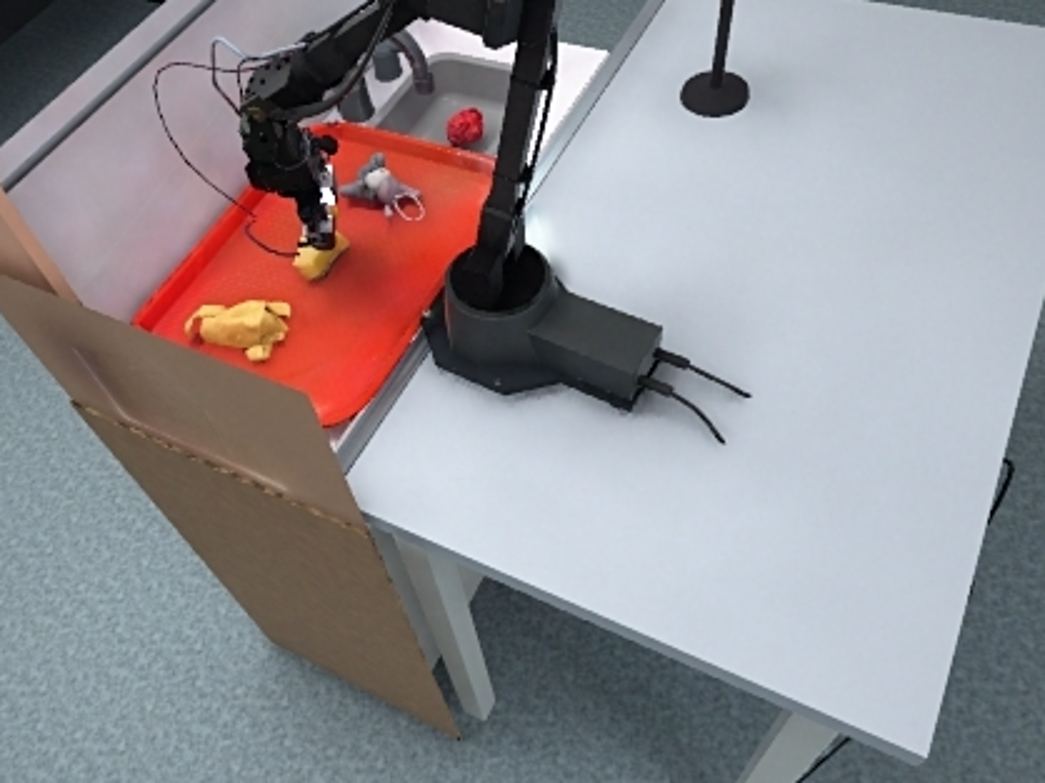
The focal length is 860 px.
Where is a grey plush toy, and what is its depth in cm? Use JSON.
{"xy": [383, 191], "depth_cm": 97.4}
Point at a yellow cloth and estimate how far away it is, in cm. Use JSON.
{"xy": [246, 328], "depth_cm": 88.3}
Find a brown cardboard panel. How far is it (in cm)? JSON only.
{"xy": [311, 599], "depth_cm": 110.7}
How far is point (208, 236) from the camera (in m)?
0.990
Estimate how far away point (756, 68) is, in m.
1.043
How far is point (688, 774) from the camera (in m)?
1.319
